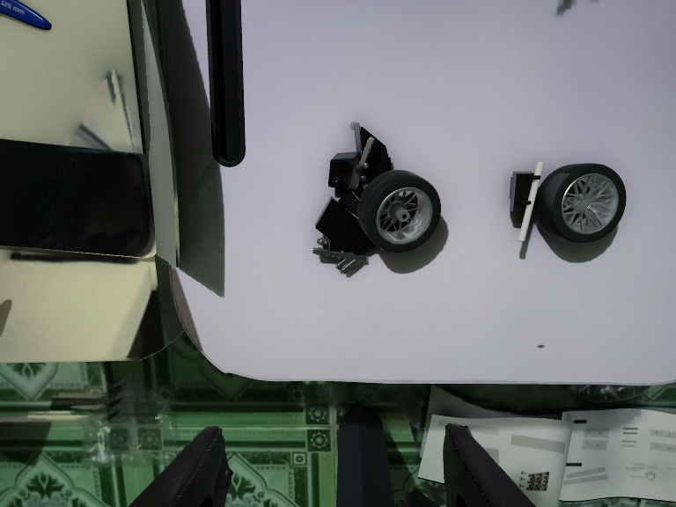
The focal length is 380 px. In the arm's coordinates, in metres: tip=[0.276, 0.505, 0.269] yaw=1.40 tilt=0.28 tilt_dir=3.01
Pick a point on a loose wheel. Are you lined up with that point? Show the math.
Loose wheel: at (426, 215)
Spot straight below the gripper: (342, 282)
Gap right in the image ≈ 0.053 m
Gap up in the image ≈ 0.048 m
Image right, in the arm's axes = (cos(yaw), sin(yaw)) = (cos(1.40), sin(1.40)) = (0.170, 0.985)
Image up, in the arm's axes = (-sin(yaw), cos(yaw)) = (-0.985, 0.170)
Move = gap right · image right + gap up · image up = 0.053 · (0.170, 0.985) + 0.048 · (-0.985, 0.170) = (-0.038, 0.060) m
Target = tip + move = (0.276, 0.505) + (-0.038, 0.060) = (0.238, 0.565) m
Length of the move = √((-0.038)² + 0.060²) = 0.071 m
Lined up (within 0.02 m)? 0.071 ≥ 0.02, so no
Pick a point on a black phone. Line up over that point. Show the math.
Black phone: at (33, 187)
Spot straight below the gripper: (342, 282)
Gap right in the image ≈ -0.226 m
Gap up in the image ≈ 0.071 m
Image right, in the arm's axes = (cos(yaw), sin(yaw)) = (cos(1.40), sin(1.40)) = (0.170, 0.985)
Image up, in the arm's axes = (-sin(yaw), cos(yaw)) = (-0.985, 0.170)
Move = gap right · image right + gap up · image up = -0.226 · (0.170, 0.985) + 0.071 · (-0.985, 0.170) = (-0.108, -0.211) m
Target = tip + move = (0.276, 0.505) + (-0.108, -0.211) = (0.168, 0.294) m
Length of the move = √((-0.108)² + (-0.211)²) = 0.237 m
Already lined up (within 0.02 m)? 0.237 ≥ 0.02, so no
